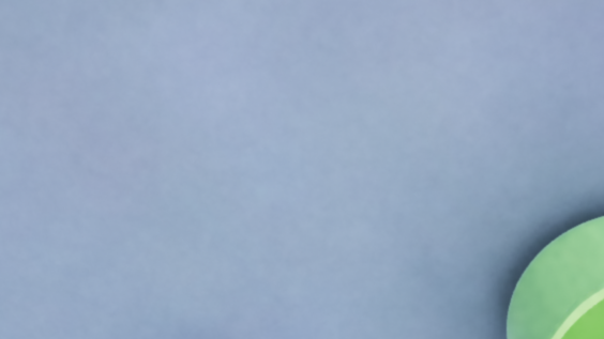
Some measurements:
Could you check if the point at (195, 58) is closer to the camera than 340 millimetres? Write 1 for yes and 0 for no.

1

Could you check if the point at (97, 261) is closer to the camera than 400 millimetres? Write 1 for yes and 0 for no.

1

Could you check if the point at (263, 183) is closer to the camera than 100 millimetres? Write 1 for yes and 0 for no.

0

Could you check if the point at (542, 1) is closer to the camera than 100 millimetres? Write 1 for yes and 0 for no.

0

Could you check if the point at (465, 17) is closer to the camera than 400 millimetres? Write 1 for yes and 0 for no.

1

